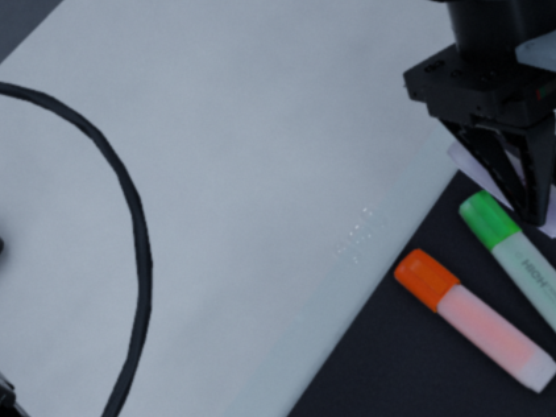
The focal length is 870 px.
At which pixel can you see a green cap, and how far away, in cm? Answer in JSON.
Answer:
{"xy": [486, 224], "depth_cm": 56.4}

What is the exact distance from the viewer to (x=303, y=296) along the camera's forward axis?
60.0 cm

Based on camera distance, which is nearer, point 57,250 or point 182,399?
point 182,399

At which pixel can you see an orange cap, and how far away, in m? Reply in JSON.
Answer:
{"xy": [428, 273], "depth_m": 0.556}

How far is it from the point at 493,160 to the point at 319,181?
20.0cm

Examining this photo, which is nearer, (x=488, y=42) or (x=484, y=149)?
(x=488, y=42)

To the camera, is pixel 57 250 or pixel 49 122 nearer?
pixel 57 250

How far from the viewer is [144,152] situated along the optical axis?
0.679 meters

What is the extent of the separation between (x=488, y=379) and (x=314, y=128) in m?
0.226

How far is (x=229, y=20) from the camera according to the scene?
71.4 cm

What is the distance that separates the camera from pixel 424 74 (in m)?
0.419

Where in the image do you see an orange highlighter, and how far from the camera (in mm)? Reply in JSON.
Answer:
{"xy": [521, 360], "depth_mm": 526}

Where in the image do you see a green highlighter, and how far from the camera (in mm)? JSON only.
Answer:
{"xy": [509, 252], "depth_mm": 554}

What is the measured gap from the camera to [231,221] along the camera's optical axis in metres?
0.637

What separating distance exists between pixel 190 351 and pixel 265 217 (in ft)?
0.354

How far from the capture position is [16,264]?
2.175 ft

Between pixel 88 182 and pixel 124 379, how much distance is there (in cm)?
36.0

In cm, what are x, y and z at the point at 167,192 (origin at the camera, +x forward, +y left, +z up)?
(65.9, 8.2, 1.3)

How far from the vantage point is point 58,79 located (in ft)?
2.389

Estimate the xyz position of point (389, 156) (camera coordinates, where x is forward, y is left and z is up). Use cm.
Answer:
(62.9, -8.1, 3.8)

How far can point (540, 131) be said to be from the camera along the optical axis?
0.398m
